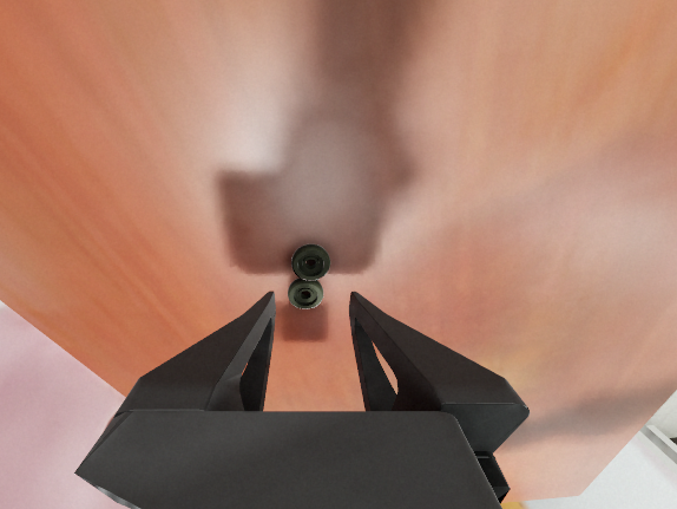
teleop here, will the dark wheel near x=301, y=272 fit between the pads at 2 in open? (yes/no)
Answer: Yes
Depth to the dark wheel near x=301, y=272, please. Answer in inches.
Answer: 6.5
